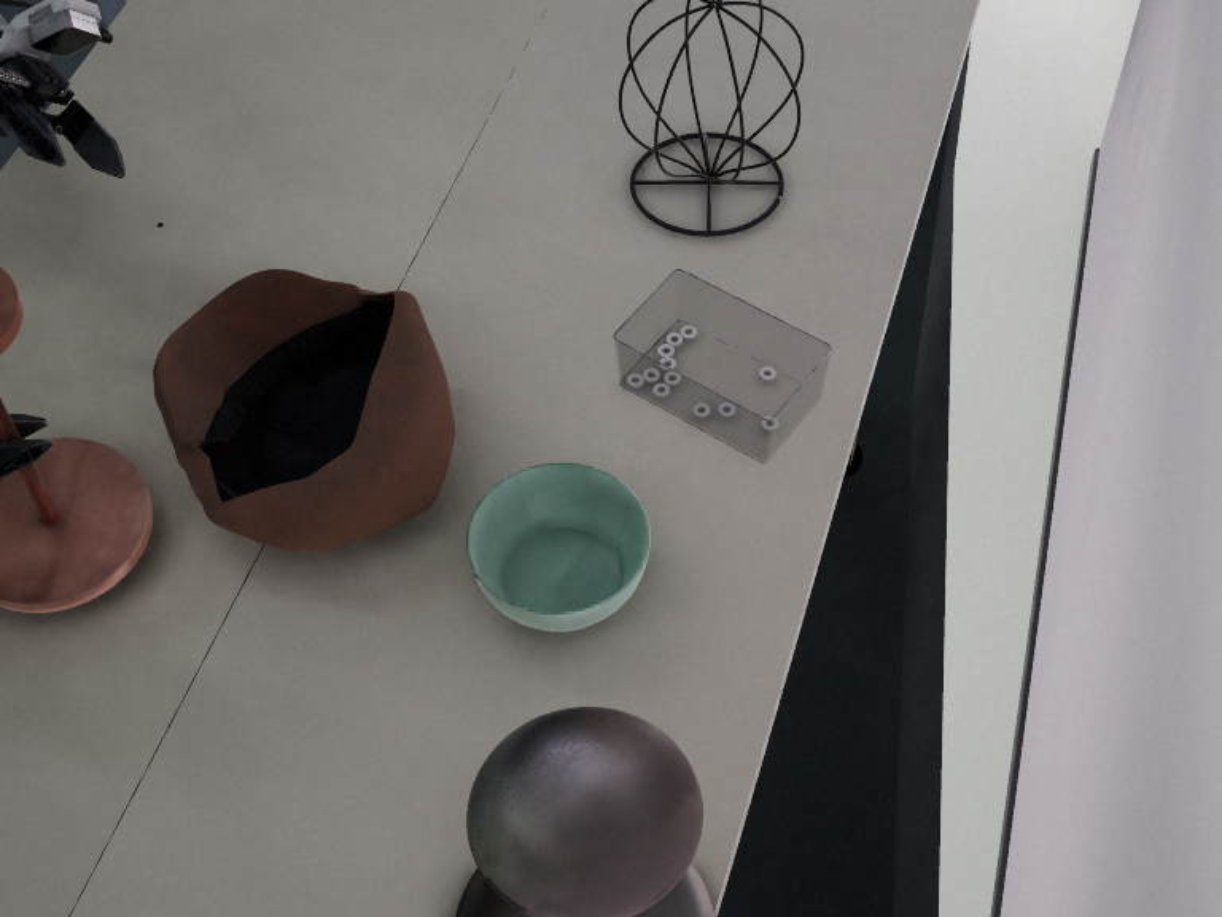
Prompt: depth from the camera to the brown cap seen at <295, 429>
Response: About 4.3 feet.

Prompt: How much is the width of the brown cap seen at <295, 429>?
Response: About 0.7 feet.

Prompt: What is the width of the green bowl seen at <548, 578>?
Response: About 0.4 feet.

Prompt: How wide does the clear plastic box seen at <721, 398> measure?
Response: About 0.3 feet.

